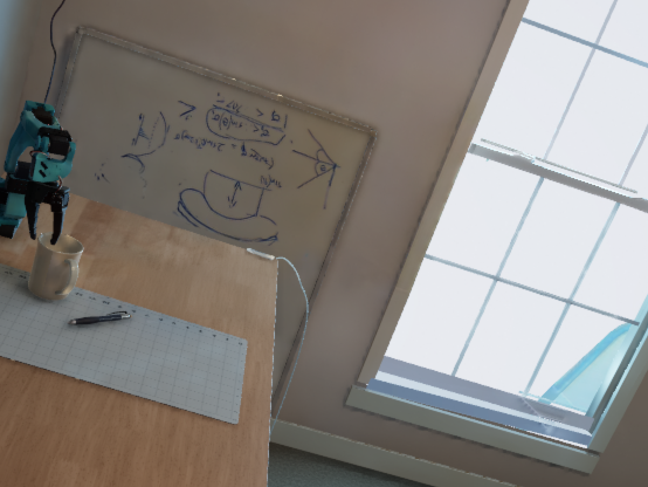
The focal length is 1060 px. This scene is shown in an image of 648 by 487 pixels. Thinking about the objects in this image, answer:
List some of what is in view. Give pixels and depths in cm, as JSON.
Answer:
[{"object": "grey cutting mat", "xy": [16, 330], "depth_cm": 173.3}, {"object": "white mug", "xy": [61, 261], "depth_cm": 182.7}]

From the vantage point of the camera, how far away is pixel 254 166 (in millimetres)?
3028

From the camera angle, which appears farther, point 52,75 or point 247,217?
point 247,217

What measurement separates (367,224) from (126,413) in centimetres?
158.8

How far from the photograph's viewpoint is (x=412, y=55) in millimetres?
2940

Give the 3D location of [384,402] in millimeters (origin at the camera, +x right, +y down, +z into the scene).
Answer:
(191, 504, 3330)

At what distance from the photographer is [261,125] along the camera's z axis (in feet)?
9.810

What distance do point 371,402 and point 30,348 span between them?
177.5 cm

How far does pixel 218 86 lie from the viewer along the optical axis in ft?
9.676

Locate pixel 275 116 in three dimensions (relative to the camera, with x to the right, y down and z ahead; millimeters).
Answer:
(-135, -352, 2983)

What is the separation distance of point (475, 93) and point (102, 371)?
160.8 centimetres

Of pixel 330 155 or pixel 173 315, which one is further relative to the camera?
pixel 330 155

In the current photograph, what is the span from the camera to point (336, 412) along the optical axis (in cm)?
335.9

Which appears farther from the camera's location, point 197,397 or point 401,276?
point 401,276

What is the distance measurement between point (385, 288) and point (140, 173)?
79.8cm

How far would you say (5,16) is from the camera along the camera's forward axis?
2.448 m

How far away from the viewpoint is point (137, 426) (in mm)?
1606

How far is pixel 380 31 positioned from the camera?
2.913 metres
